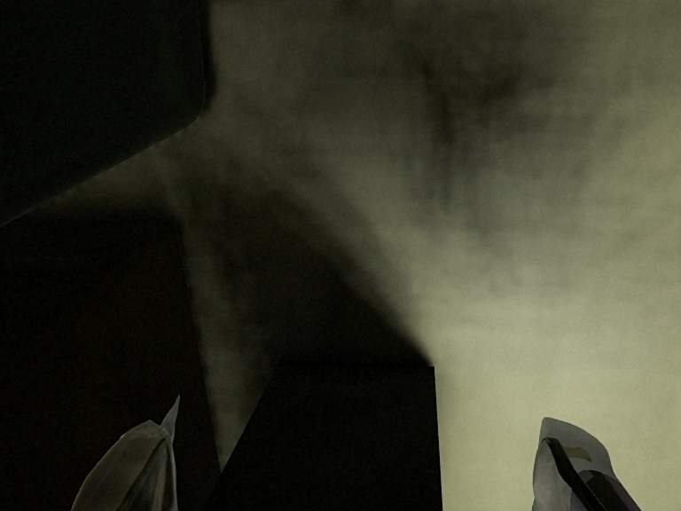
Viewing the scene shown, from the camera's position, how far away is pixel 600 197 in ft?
0.486

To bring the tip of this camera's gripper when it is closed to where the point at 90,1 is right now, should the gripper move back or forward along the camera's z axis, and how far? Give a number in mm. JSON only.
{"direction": "back", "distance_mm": 32}

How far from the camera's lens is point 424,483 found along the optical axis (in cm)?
12.6

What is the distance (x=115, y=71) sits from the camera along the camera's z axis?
0.317ft

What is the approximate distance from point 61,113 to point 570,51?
0.108 m

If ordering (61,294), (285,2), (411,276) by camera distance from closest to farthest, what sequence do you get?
1. (61,294)
2. (285,2)
3. (411,276)

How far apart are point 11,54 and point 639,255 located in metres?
0.142

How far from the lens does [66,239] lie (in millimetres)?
147

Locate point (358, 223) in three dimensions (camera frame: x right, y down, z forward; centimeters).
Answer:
(0.5, -0.8, 15.7)

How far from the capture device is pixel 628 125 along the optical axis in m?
0.141

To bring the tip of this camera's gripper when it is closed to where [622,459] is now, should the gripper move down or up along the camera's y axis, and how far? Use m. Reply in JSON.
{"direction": "down", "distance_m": 0.022}

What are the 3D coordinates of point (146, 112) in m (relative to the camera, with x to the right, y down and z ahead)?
(-0.035, -0.026, 0.109)

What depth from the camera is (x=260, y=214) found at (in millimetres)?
159

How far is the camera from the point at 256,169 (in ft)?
0.508

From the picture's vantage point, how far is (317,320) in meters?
0.169

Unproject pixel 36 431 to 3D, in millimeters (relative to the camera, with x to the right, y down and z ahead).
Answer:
(-50, 29, 99)

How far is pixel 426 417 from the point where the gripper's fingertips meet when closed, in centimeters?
3.3

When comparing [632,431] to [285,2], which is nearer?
[285,2]

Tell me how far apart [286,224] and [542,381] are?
83 millimetres

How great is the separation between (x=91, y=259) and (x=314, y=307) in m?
0.060

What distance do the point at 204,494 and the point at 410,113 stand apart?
121 mm

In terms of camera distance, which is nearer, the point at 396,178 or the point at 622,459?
the point at 396,178

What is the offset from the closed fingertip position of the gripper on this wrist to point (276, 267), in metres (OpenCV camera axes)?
(-0.020, -0.034, 0.045)

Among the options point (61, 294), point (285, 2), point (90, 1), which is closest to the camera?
point (90, 1)

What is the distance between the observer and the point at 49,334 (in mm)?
105

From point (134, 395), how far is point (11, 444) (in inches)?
1.61
